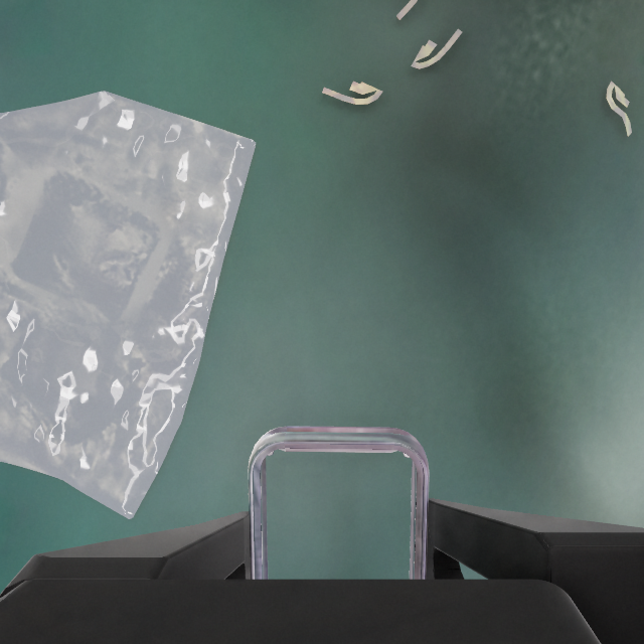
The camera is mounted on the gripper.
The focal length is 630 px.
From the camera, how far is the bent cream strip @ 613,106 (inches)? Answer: The depth is 7.9 inches.
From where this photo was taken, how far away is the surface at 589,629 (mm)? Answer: It's 69 millimetres away.
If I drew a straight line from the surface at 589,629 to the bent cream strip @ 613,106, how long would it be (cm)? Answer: About 17.8 centimetres.
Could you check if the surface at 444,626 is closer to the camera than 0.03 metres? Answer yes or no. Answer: no
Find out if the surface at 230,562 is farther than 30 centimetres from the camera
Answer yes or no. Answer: no
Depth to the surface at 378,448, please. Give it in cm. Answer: Close to 14.4 centimetres.
